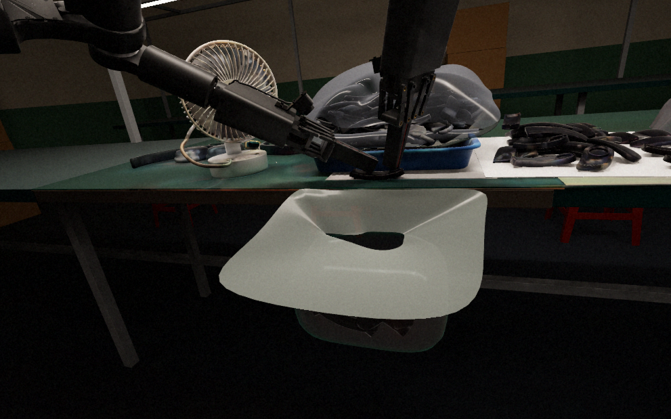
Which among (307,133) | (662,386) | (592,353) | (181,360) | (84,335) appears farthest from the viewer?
(84,335)

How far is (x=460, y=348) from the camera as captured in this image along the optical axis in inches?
44.19

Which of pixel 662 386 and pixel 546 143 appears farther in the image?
pixel 662 386

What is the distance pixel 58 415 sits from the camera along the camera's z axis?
1026 millimetres

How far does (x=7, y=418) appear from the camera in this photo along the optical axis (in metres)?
1.033

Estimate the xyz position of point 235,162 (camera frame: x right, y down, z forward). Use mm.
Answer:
(-183, -86, 597)

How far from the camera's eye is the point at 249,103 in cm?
40.9

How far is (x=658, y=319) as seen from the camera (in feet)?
3.799

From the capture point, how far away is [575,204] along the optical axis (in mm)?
407

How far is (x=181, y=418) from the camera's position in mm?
973

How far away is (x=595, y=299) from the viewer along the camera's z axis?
128.5 centimetres

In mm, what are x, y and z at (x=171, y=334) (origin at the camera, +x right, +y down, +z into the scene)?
(-673, 511, 1339)

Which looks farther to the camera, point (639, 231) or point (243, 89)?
point (639, 231)

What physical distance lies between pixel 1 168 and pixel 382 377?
4.508 ft

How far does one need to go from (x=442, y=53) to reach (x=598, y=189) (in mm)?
251

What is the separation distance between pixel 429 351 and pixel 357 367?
255 mm

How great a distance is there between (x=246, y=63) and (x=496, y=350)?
3.733 feet
